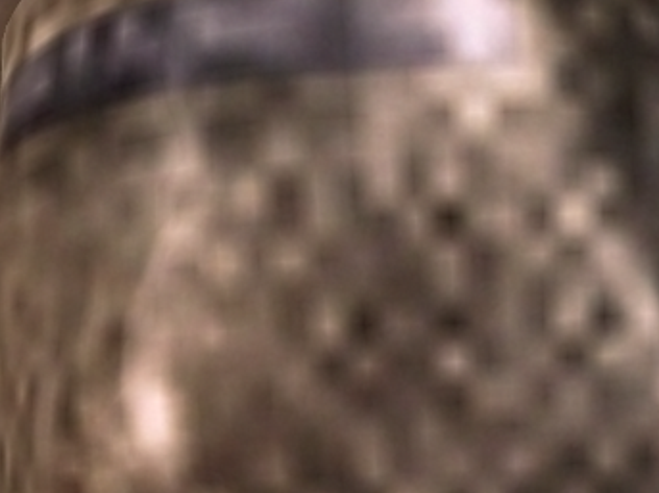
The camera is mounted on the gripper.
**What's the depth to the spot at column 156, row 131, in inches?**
~2.1 inches

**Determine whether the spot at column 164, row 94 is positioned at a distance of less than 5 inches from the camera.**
yes

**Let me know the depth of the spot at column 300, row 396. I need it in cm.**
~5.2 centimetres

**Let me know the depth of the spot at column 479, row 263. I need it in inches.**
~2.1 inches

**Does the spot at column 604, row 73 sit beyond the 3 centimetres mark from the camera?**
yes

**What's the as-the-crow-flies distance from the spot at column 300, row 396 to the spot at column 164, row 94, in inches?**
~0.7 inches

